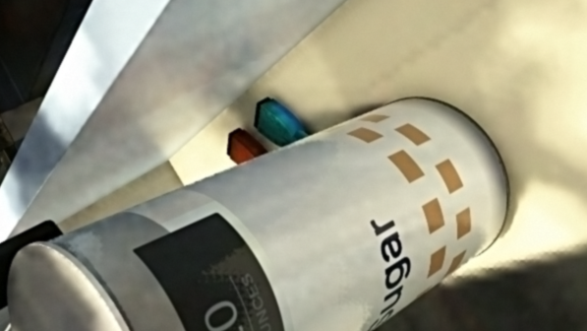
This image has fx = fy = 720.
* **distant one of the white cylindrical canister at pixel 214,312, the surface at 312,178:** the surface at 312,178
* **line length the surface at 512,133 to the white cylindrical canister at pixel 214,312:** 153 mm
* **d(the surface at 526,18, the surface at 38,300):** 189 mm
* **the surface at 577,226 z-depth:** 290 mm
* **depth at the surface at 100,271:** 184 mm
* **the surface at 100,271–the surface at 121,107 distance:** 72 mm
